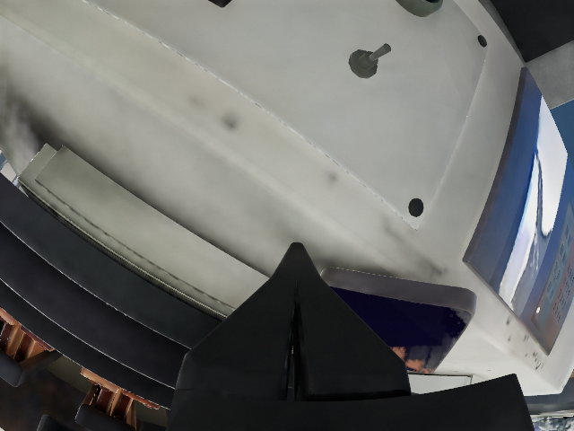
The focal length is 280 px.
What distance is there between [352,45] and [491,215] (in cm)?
10.6

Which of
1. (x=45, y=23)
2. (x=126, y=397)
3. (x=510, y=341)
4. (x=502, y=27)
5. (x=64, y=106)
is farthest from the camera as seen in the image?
(x=502, y=27)

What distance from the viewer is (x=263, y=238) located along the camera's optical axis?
0.409ft

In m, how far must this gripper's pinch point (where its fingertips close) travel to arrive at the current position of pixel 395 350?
0.108

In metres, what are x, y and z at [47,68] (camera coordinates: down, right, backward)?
(-0.059, -0.097, -0.074)

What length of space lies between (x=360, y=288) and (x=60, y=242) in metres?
0.125

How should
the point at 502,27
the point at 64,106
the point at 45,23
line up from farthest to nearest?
the point at 502,27 → the point at 64,106 → the point at 45,23

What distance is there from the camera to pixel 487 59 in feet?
0.392

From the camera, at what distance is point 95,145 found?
0.110 meters

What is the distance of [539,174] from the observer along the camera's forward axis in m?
0.135

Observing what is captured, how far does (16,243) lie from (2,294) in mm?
49

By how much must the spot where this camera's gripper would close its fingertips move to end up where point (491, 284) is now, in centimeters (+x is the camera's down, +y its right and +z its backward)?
(2.2, 10.9, -0.5)

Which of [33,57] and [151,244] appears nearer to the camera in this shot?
[33,57]

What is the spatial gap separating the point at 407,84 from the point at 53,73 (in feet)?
0.478

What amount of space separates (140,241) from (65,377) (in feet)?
1.735

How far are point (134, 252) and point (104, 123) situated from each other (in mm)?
67

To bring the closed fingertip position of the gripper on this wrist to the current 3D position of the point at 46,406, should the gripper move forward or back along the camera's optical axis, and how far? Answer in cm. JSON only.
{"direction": "forward", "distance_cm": 11.8}

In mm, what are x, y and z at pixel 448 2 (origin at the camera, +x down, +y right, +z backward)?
(-118, 90, -108)

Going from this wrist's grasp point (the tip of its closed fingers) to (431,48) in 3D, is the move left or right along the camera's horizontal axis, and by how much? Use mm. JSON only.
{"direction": "right", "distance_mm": 64}

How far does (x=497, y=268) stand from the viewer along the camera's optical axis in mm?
125

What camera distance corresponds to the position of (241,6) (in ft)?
0.263

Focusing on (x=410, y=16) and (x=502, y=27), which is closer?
(x=410, y=16)

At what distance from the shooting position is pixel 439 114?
0.354ft

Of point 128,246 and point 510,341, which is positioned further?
point 510,341

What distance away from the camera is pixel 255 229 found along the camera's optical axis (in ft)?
0.395

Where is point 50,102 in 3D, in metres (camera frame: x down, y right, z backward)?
(-0.053, -0.111, -0.093)

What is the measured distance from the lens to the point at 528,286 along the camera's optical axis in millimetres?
143
